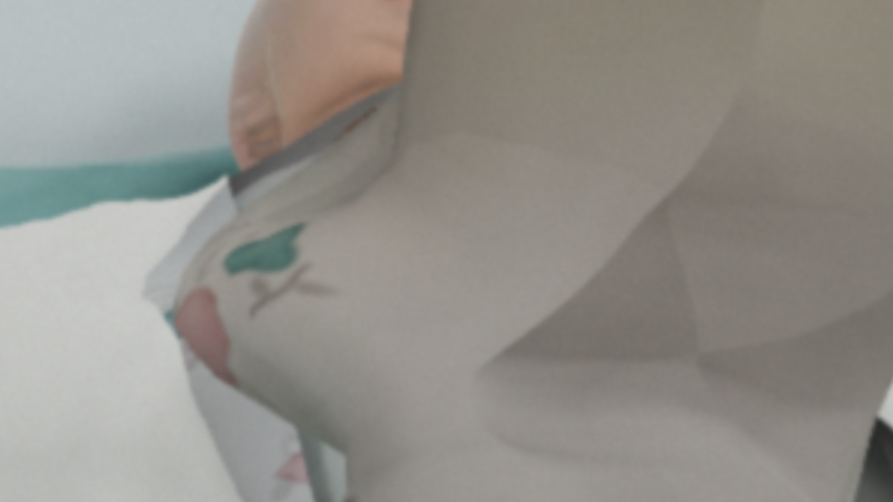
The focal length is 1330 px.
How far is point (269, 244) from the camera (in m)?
0.12
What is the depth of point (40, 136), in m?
0.59
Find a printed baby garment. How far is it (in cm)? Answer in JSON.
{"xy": [551, 410], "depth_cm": 10.7}
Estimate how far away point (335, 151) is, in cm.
13.3
